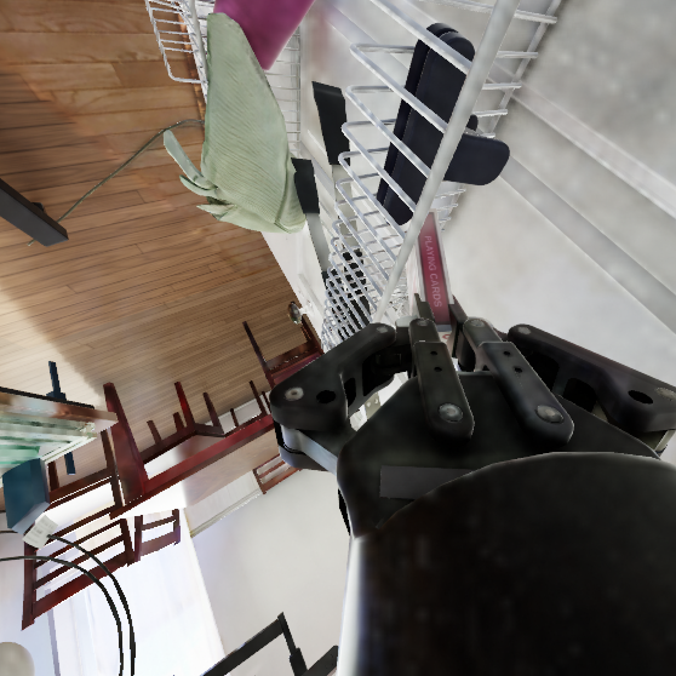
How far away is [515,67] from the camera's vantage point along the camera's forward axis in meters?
0.132

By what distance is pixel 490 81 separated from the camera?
15.4cm

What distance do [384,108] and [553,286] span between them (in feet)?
0.729

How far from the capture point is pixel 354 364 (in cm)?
10.3

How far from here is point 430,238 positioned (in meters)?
0.162

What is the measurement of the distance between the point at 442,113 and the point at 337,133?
6.24 inches

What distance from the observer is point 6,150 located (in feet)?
3.092

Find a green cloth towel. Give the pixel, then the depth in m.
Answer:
[256,147], 0.299 m

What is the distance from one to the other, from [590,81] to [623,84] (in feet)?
0.049

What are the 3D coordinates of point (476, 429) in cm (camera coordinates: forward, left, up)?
(7.1, -4.0, -2.4)

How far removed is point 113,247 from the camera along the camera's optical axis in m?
1.307

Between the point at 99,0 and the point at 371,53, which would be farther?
the point at 99,0

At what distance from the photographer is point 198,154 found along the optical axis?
1107mm

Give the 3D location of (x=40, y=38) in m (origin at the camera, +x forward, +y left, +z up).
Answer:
(0.774, 0.679, 0.729)

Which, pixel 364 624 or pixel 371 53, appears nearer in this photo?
pixel 364 624

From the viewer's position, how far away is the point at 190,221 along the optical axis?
1.329 metres

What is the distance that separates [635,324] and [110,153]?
1377 millimetres
